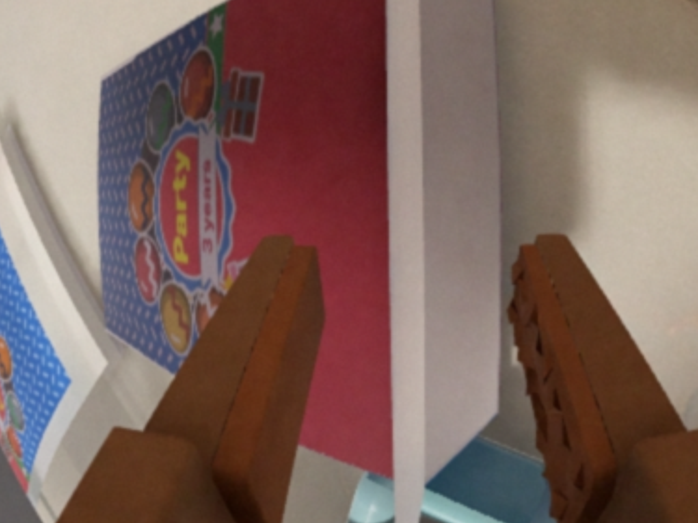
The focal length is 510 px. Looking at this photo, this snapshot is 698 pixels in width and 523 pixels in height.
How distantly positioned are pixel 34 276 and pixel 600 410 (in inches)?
11.97

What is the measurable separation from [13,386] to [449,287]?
0.968 feet

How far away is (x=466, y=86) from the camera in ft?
0.372

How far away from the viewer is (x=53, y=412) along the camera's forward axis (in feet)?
0.819

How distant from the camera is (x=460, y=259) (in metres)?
0.115

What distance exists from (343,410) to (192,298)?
0.224 ft

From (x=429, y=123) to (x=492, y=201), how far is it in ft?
0.123

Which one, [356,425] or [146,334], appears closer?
[356,425]

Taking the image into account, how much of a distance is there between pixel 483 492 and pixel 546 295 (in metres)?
0.084

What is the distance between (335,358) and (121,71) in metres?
0.162

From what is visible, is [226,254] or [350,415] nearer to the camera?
[350,415]

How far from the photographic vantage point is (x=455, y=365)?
0.116m

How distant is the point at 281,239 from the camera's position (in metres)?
0.065

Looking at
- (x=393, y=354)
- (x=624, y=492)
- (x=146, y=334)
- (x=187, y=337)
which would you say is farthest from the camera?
(x=146, y=334)

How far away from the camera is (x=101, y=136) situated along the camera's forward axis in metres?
0.218

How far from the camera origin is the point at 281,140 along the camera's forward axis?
4.71 inches

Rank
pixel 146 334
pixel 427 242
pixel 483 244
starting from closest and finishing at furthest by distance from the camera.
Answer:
pixel 427 242 < pixel 483 244 < pixel 146 334

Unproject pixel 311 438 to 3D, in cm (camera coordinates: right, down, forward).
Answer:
(-1.0, 4.6, 12.5)

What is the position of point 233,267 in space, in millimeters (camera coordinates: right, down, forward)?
(-32, 2, 140)

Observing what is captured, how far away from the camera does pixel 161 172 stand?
0.554 ft

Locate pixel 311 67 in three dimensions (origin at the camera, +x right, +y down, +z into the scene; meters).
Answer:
(-0.009, -0.044, 0.111)

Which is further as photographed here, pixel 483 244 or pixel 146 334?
pixel 146 334

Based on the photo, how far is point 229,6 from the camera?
0.132m
